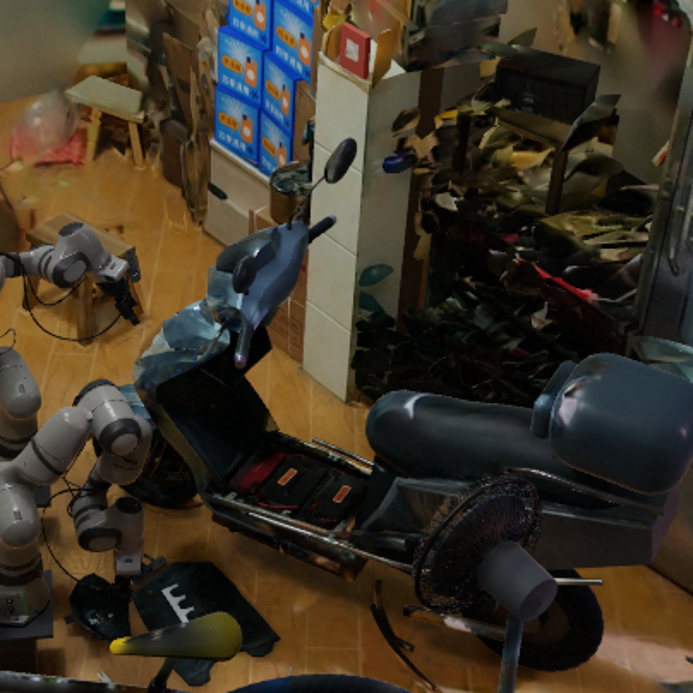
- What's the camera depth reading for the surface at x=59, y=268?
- 12.4 ft
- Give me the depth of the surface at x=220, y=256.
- 11.6 ft
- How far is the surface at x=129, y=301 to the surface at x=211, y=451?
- 1.6 ft
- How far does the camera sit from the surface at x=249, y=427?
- 13.2 ft
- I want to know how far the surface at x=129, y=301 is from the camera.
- 13.1 ft
